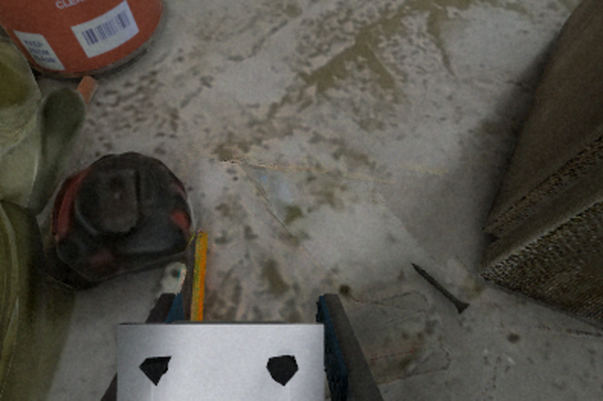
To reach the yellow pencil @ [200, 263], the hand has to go left.
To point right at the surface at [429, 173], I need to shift 11 centimetres right and 4 centimetres up.
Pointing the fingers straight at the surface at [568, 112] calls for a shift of 15 centimetres right and 8 centimetres up.
